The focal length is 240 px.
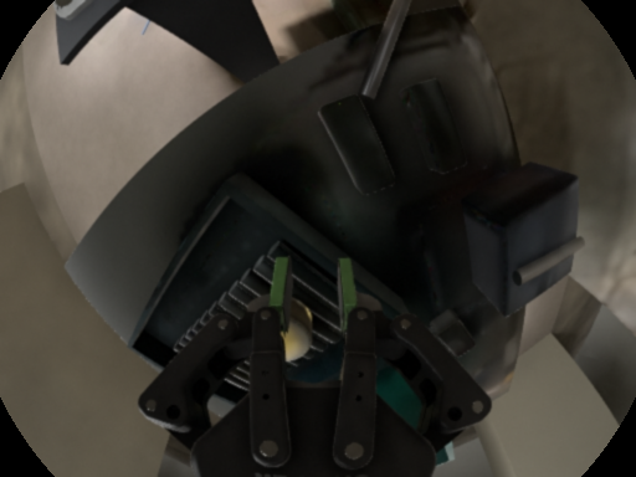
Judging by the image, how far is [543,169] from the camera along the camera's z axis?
167 mm

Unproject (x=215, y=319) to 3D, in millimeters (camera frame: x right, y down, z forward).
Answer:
(-45, 36, 98)

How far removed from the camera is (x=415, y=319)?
0.319 ft

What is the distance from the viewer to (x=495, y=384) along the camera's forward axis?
15.26 inches

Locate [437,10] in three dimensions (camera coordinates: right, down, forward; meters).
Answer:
(0.108, -0.206, 0.133)

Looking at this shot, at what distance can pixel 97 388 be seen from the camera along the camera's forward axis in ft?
2.91

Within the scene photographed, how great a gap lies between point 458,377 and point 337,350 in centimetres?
21.9

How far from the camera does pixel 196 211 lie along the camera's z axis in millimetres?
207

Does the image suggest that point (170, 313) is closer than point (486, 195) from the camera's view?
No

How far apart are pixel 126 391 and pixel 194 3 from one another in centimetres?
199.0

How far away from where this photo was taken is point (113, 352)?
3.799 feet

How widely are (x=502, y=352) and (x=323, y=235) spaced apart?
0.41m

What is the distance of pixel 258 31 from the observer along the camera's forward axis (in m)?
0.32

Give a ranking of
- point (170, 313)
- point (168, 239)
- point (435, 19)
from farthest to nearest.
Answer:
point (170, 313) → point (168, 239) → point (435, 19)

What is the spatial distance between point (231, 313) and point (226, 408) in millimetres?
275

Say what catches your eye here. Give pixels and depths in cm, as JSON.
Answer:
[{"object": "dark grey box", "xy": [540, 220], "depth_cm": 14.5}, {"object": "dark block", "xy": [426, 111], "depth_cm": 15.5}, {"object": "silver metal rod", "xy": [373, 83], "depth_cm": 15.6}]

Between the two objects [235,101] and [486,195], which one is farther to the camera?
[486,195]

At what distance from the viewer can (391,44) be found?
14.2 centimetres
